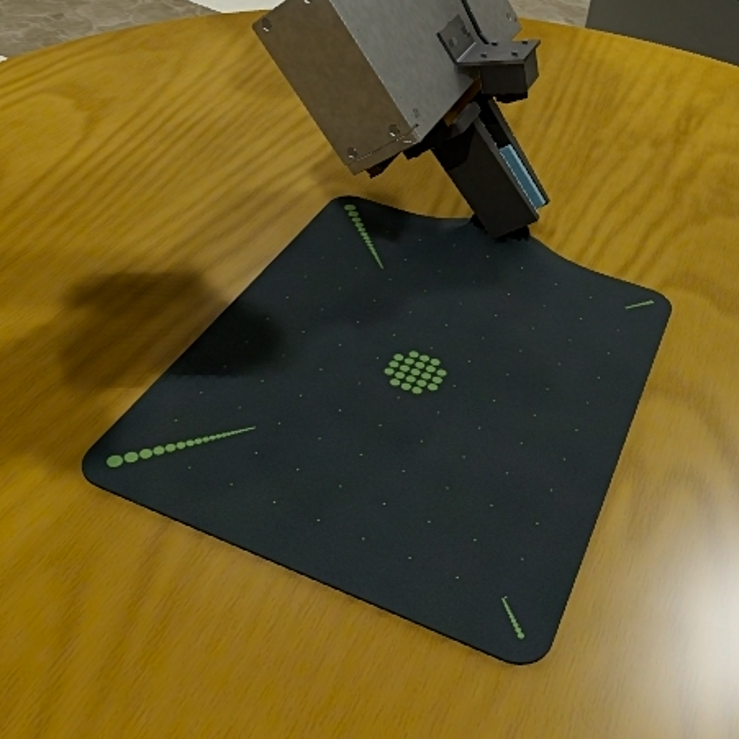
Along the viewing direction, how far away is the surface at (584, 153)?
Answer: 63.5 cm
Depth comparison between the surface at (516, 246) and the surface at (595, 392): which is farther?
Answer: the surface at (516, 246)
Find which of the surface at (630, 507) and the surface at (495, 287) lies farther from the camera.
Answer: the surface at (495, 287)
Give me the direct distance from the surface at (595, 392) to the surface at (585, 94).
Answer: 32.7 cm
Give the depth of the surface at (457, 131) relative to the camera.
Answer: 46.9 cm
Quick check: how far is the surface at (584, 153) from the surface at (495, 287)?
Answer: 17.5 cm
